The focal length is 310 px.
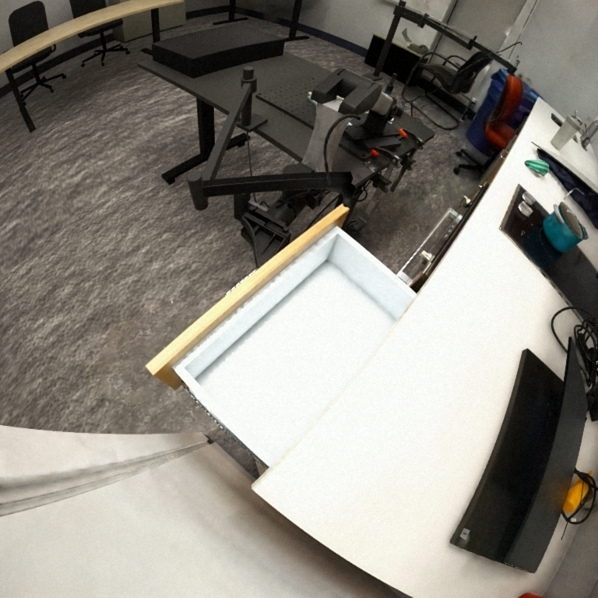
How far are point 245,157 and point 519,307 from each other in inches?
69.07

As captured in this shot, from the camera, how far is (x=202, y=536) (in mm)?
231

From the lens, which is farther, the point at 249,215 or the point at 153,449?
the point at 249,215

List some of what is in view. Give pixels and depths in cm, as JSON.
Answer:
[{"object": "teal pot", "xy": [555, 222], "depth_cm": 57.0}, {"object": "navy blue cloth", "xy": [574, 191], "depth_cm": 76.9}, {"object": "open black laptop", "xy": [543, 402], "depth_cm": 39.9}, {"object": "shaker bottle", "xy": [565, 130], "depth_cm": 91.3}, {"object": "yellow bottle", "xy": [573, 497], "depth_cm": 30.9}]

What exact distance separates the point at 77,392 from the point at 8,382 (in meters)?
0.453

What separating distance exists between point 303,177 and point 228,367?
0.344m

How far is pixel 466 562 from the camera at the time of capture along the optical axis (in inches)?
11.16

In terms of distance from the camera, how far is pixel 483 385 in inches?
16.22

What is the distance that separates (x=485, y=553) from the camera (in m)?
0.277

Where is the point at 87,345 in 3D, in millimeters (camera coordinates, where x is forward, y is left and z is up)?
(1139, 953, -209)

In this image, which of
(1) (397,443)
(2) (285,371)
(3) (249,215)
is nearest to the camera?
(1) (397,443)

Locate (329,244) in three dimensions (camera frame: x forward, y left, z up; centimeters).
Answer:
(58.8, -6.0, 10.6)

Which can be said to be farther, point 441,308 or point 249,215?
point 249,215

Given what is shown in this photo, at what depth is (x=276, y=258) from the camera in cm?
49.1

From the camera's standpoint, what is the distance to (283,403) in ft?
1.680

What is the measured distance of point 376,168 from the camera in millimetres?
783

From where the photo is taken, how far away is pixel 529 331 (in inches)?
18.73

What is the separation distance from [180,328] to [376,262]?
0.981 m
